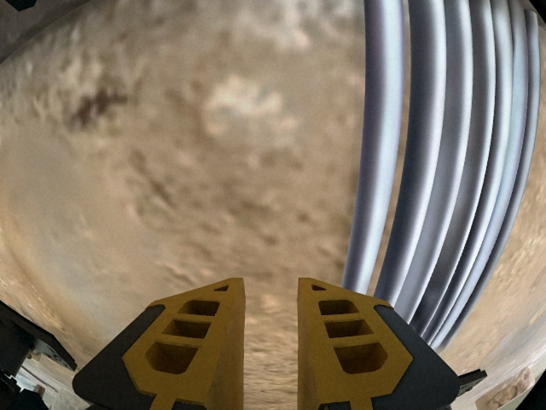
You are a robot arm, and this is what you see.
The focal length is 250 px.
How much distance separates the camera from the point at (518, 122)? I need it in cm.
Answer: 5.4 cm
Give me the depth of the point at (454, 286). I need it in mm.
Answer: 91 mm
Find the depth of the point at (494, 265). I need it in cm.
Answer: 8.4 cm
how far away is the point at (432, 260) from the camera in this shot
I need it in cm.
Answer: 8.2 cm
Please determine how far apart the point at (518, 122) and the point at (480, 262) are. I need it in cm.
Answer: 6.4 cm
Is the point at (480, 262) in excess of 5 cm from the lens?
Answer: yes
